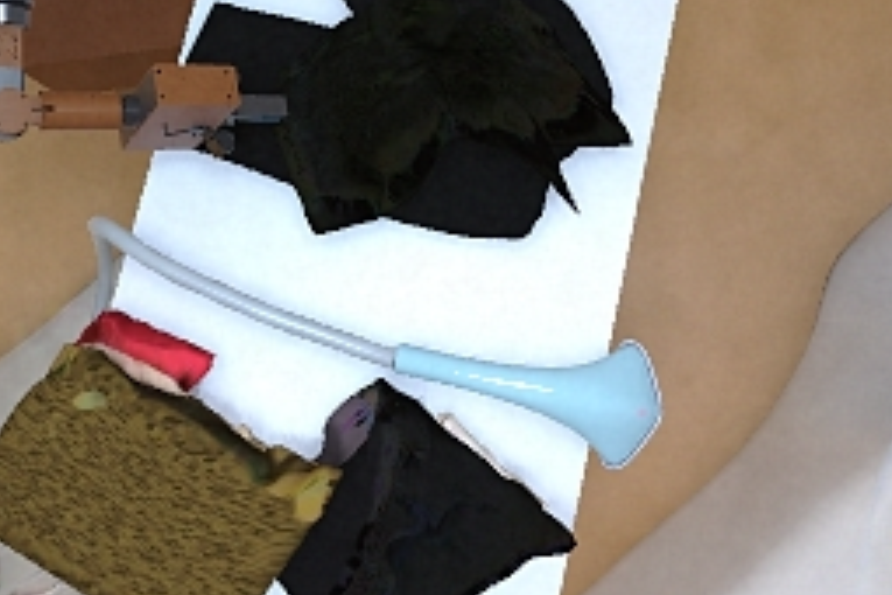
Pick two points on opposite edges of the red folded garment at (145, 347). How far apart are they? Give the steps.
True size ≈ 14.9 cm
Endpoints: (91, 324), (205, 373)
Size in pixels = √((205 − 91)² + (373 − 324)²) = 124 px
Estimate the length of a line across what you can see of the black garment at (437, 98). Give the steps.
True size ≈ 35.1 cm
Endpoints: (287, 111), (590, 86)
Size in pixels = √((590 − 287)² + (111 − 86)²) = 304 px
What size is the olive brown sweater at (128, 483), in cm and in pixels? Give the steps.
True size ≈ 33.1 cm
Endpoints: (11, 413), (279, 574)
Size in pixels = √((279 − 11)² + (574 − 413)²) = 313 px
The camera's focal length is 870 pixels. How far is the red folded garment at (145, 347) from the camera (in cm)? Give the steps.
Distance from the camera = focal length × true size ÷ size in pixels = 870 × 14.9 ÷ 124 = 104.5 cm
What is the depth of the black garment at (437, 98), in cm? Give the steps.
Distance from the camera = focal length × true size ÷ size in pixels = 870 × 35.1 ÷ 304 = 100.5 cm
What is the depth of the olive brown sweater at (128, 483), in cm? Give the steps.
Distance from the camera = focal length × true size ÷ size in pixels = 870 × 33.1 ÷ 313 = 92.0 cm
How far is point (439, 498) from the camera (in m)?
0.92
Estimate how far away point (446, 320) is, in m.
1.04
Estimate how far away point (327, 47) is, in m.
1.08
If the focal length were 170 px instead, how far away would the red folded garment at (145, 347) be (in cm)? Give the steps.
Distance from the camera = focal length × true size ÷ size in pixels = 170 × 14.9 ÷ 124 = 20.4 cm
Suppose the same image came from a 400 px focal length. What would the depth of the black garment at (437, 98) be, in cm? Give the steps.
Distance from the camera = focal length × true size ÷ size in pixels = 400 × 35.1 ÷ 304 = 46.2 cm
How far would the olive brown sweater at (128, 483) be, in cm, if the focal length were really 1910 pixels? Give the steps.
Distance from the camera = focal length × true size ÷ size in pixels = 1910 × 33.1 ÷ 313 = 202.0 cm
